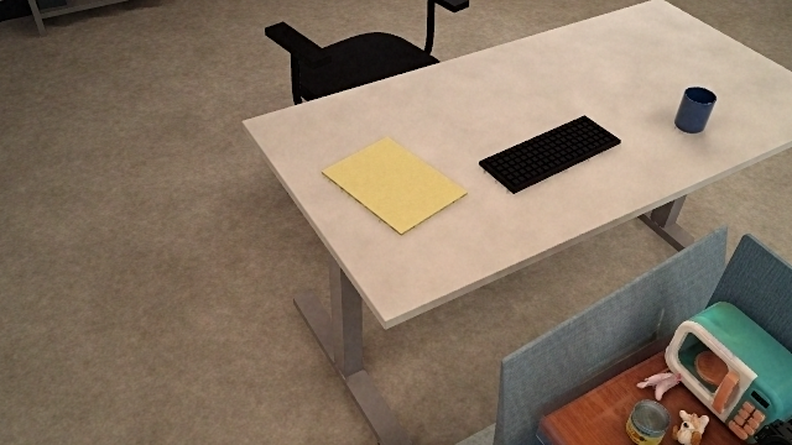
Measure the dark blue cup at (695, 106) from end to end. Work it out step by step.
Physical size ≈ 12.2 cm
Edges: (686, 132), (703, 87)
Size in pixels = √((703 - 686)² + (132 - 87)²) = 48 px
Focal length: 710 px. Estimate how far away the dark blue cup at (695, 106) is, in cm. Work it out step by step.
Distance from the camera = focal length · physical size / size in pixels = 710 · 12.2 / 48 = 180.5 cm
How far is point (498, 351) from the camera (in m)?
2.202
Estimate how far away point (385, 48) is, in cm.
257.5
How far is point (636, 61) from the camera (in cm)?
209.4
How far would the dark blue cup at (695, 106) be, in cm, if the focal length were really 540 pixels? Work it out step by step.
Distance from the camera = focal length · physical size / size in pixels = 540 · 12.2 / 48 = 137.2 cm
